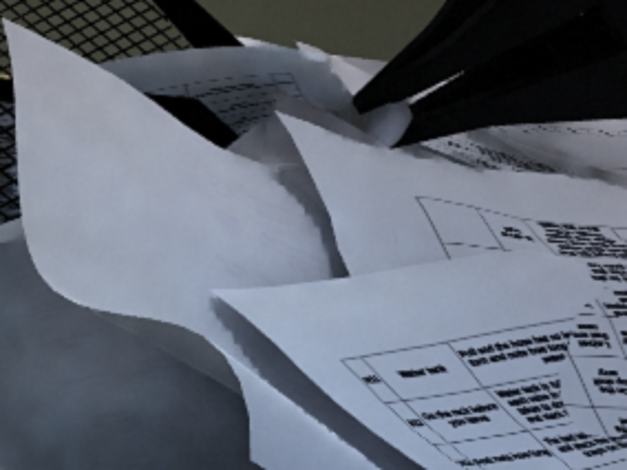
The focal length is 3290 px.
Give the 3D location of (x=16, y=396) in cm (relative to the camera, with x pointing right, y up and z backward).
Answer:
(-6.4, -3.5, -70.4)

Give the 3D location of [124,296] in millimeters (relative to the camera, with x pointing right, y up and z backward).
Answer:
(-40, -13, -695)

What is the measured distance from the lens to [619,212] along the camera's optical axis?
84.1 cm

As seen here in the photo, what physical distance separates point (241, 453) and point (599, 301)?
125mm

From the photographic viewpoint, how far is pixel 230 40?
1.07 m

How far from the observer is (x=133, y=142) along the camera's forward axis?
0.75m

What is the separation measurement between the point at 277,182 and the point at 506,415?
0.325 ft

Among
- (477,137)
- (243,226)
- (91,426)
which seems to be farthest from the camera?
(477,137)

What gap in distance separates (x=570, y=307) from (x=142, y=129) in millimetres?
111

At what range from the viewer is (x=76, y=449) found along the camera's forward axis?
68.7cm

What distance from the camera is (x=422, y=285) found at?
76.0cm

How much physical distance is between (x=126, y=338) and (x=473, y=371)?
0.08 metres

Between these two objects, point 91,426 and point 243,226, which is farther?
point 243,226

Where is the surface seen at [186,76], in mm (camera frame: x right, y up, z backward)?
(-40, 50, -1034)

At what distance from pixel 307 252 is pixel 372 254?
0.64 inches

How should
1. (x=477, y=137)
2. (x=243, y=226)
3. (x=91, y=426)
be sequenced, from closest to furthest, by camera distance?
1. (x=91, y=426)
2. (x=243, y=226)
3. (x=477, y=137)

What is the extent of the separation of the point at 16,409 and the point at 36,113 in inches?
2.92

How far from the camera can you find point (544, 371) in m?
0.75

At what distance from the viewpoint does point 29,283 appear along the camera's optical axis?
751 millimetres

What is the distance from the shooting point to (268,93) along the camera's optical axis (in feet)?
3.32

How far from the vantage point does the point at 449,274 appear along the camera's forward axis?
0.77 m

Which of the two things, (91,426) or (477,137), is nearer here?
(91,426)
